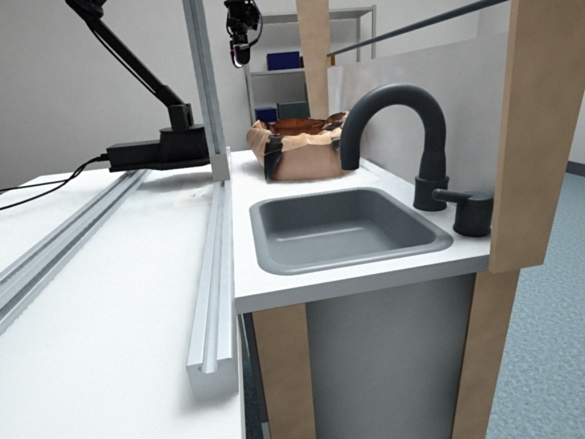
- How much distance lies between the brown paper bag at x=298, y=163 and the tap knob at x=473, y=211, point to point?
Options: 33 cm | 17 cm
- 33 cm
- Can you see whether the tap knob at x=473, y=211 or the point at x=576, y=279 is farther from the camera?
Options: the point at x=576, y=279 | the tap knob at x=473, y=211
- the point at x=576, y=279
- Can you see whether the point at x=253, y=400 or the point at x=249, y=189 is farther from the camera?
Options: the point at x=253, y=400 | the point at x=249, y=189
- the point at x=253, y=400
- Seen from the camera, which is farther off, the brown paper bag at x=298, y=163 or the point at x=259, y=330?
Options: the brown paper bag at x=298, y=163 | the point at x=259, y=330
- the brown paper bag at x=298, y=163
